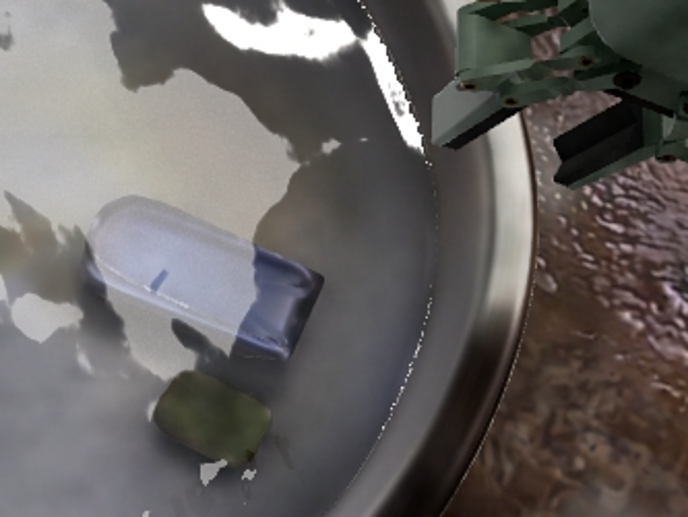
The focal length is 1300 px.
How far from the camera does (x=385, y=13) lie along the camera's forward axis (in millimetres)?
683

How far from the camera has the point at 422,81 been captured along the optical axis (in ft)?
2.183

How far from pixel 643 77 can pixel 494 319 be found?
0.485ft

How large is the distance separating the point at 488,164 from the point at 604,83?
5.93 inches

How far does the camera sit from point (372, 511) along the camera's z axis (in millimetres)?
544

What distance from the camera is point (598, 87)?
0.474 m

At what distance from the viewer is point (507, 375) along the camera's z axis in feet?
1.870

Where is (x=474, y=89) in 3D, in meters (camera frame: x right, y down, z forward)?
(0.049, -0.063, 0.481)

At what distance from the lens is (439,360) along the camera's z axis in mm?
593

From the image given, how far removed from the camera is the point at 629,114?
1.751 feet

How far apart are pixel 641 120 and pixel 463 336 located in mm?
126

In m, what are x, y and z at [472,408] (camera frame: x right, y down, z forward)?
(0.056, 0.065, 0.561)

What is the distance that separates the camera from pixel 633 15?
429mm

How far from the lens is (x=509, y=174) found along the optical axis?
2.007ft

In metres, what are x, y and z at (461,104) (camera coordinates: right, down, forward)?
(0.047, -0.062, 0.518)

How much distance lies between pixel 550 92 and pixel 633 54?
43 millimetres
